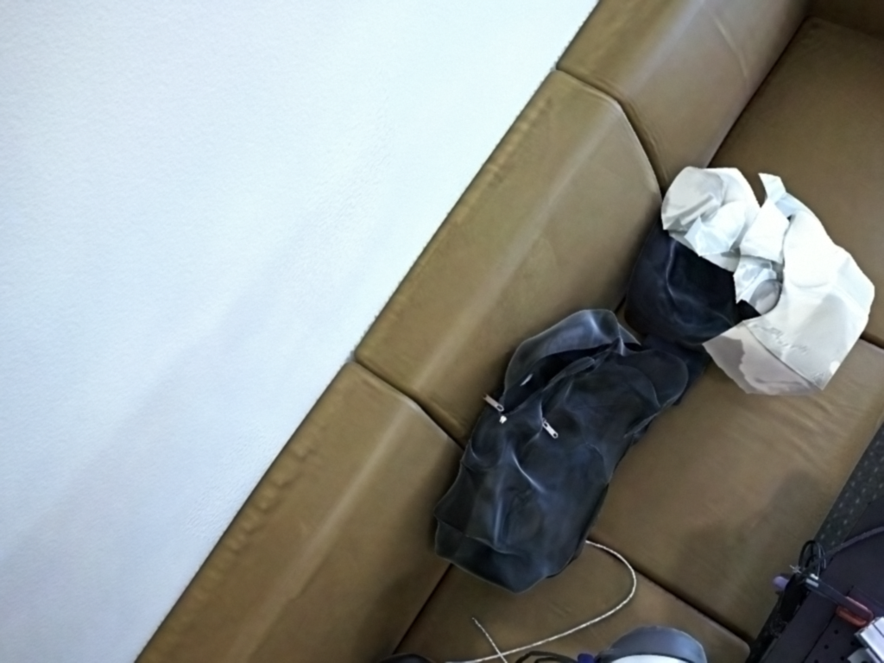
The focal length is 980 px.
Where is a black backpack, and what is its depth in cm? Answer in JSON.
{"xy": [552, 394], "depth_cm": 162.3}
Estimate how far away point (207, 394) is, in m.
1.204
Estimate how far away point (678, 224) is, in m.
1.728
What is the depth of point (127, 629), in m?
1.362
